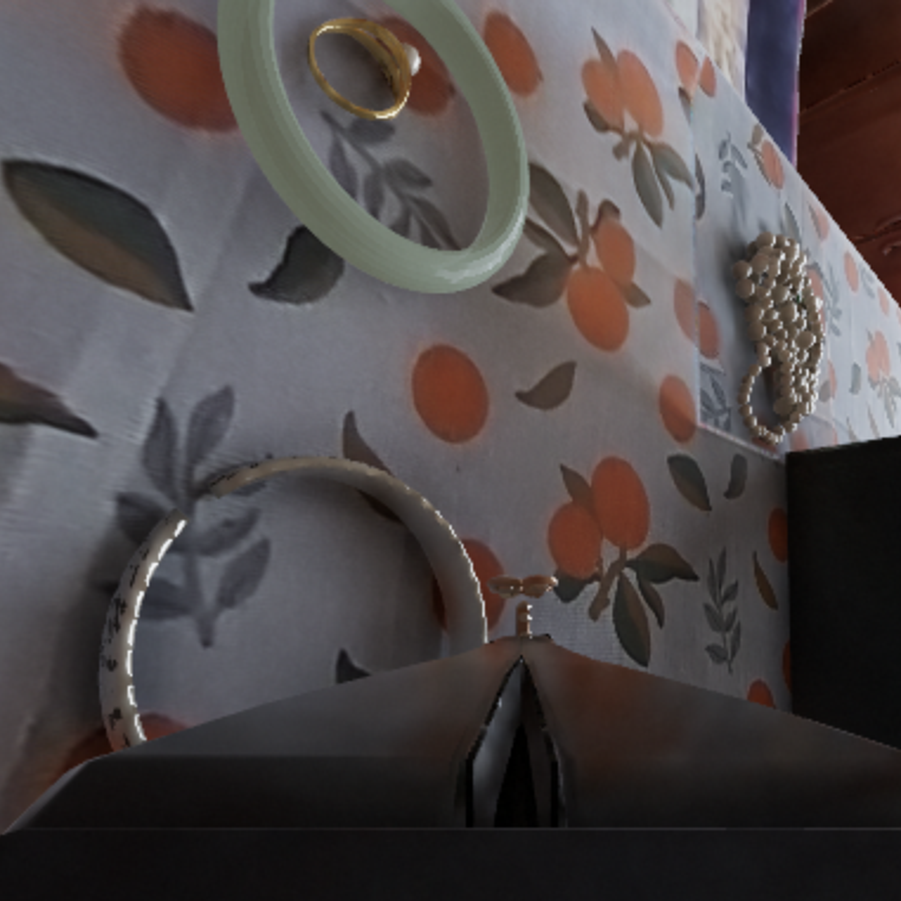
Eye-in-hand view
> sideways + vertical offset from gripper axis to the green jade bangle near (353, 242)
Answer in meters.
0.031 m left, 0.068 m up
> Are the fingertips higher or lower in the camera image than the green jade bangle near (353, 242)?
lower
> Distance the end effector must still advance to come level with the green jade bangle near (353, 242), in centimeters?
around 3.5 cm
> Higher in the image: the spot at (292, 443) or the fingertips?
the spot at (292, 443)
